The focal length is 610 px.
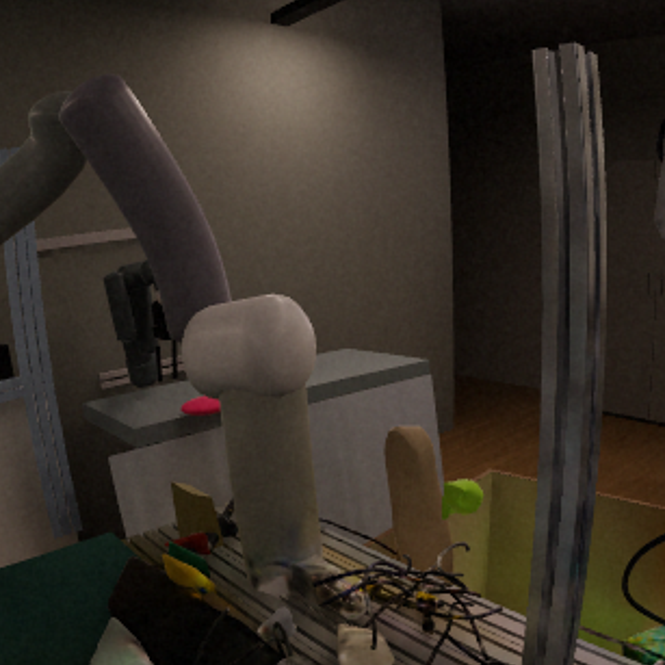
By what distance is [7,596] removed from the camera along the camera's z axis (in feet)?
2.601

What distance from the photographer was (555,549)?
0.362 meters

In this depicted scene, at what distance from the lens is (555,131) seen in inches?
13.03

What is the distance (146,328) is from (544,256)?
182.9cm

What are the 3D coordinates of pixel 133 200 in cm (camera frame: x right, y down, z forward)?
(-26.1, -18.0, 77.5)

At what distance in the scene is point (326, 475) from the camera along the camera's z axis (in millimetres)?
2180

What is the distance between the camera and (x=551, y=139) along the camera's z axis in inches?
12.87

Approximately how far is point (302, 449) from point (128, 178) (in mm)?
425

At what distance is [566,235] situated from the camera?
0.337m

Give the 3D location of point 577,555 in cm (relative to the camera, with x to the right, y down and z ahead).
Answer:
(15.6, 13.8, 34.9)

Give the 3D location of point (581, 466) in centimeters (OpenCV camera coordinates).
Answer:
(14.8, 7.6, 33.7)

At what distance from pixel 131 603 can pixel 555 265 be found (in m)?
0.706

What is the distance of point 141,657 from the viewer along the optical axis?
23.63 inches

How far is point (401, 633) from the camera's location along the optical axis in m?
0.707

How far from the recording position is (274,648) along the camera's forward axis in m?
0.677

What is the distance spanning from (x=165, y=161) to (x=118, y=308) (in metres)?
1.213

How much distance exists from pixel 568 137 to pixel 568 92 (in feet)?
0.088
